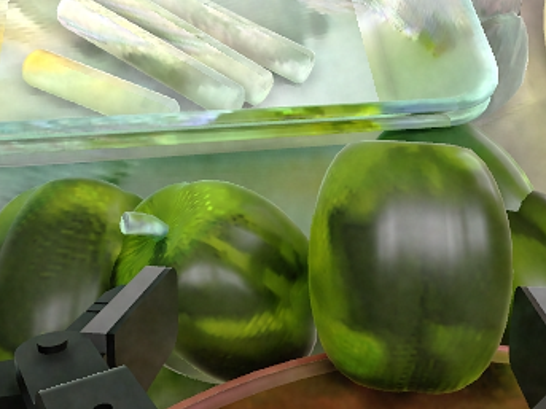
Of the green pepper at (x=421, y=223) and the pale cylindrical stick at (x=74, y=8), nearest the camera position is the green pepper.
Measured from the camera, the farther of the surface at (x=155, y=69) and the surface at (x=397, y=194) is the surface at (x=155, y=69).
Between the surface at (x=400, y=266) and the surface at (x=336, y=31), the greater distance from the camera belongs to the surface at (x=336, y=31).
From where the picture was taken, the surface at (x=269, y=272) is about 24 centimeters away.
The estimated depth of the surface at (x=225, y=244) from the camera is 23 centimeters.
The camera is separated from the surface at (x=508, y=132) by 39 centimeters.
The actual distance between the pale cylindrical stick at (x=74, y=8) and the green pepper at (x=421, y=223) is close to 27 centimeters.
